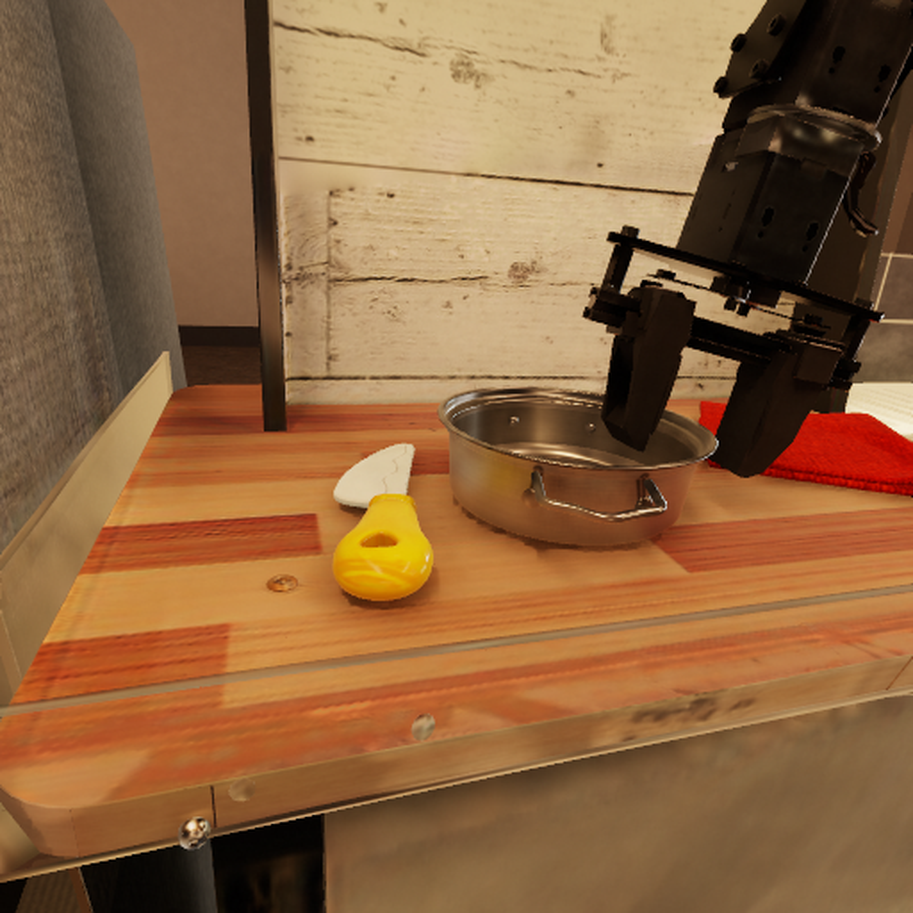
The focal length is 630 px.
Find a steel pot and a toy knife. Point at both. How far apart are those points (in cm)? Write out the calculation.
Steel pot: pixel (528, 489), depth ≈ 19.3 cm
Toy knife: pixel (402, 559), depth ≈ 16.0 cm
Offset in the image plane ≈ 3.9 cm
Depth offset = 19.3 - 16.0 = 3.3 cm
Straight-line distance = sqrt(offset in the image plane^2 + depth offset^2) = sqrt(3.9^2 + 3.3^2) = 5.1 cm
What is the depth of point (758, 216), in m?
0.193
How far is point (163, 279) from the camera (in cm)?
63.8
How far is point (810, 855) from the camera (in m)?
0.178
